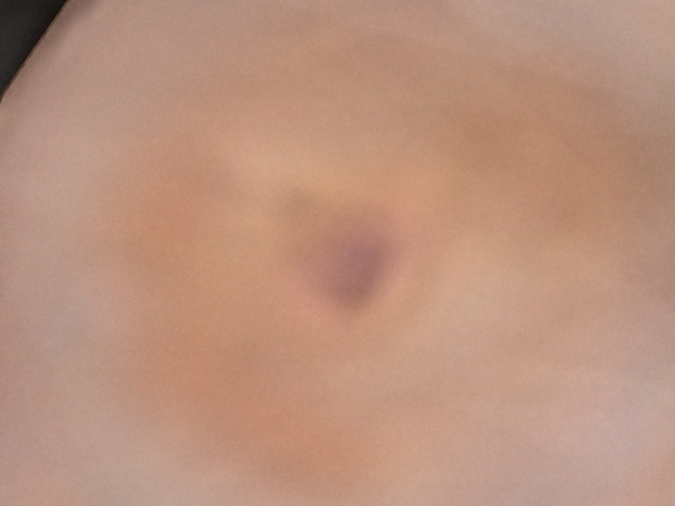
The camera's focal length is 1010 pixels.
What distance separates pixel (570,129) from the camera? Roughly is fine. Relative to the camera, pixel (570,129) sits at a depth of 0.09 metres.
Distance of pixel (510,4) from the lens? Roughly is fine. The distance between the lens and pixel (510,4) is 0.10 metres.
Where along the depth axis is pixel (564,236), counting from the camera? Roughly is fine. The camera sees pixel (564,236) at a depth of 0.09 metres.
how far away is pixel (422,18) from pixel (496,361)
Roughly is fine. From pixel (496,361) to pixel (422,18) it is 0.03 metres.
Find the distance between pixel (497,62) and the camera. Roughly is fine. In this image, the depth of pixel (497,62) is roughly 0.10 metres.
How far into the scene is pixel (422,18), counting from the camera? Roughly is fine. The z-distance from the camera to pixel (422,18) is 0.10 metres.
